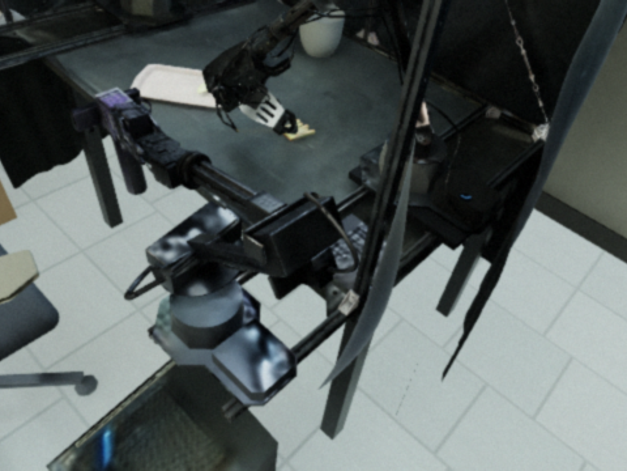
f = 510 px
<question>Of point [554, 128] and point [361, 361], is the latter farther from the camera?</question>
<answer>Yes</answer>
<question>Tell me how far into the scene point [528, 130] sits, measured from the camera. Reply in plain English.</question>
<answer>Looks like 1.26 m.</answer>
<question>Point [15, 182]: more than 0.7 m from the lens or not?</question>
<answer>Yes</answer>
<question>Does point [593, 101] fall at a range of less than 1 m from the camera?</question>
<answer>No</answer>
